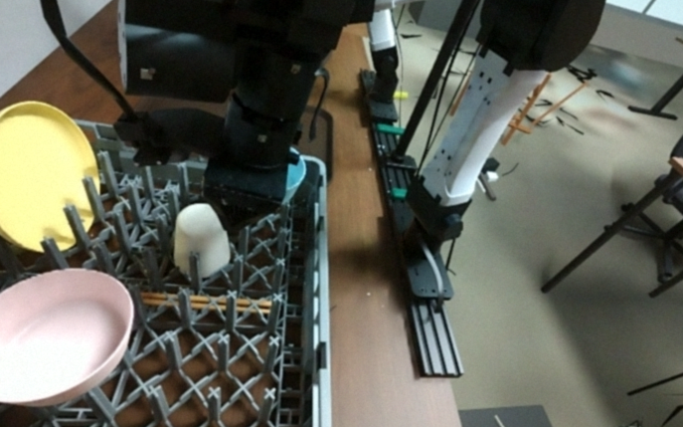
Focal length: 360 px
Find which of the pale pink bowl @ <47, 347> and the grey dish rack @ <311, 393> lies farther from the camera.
the grey dish rack
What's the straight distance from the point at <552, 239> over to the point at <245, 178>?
approximately 83.4 inches
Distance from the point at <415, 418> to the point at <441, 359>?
approximately 3.5 inches
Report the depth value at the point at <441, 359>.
approximately 20.4 inches
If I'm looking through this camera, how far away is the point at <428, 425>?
approximately 18.4 inches
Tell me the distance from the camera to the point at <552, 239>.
approximately 78.7 inches
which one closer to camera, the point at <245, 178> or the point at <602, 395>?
the point at <245, 178>
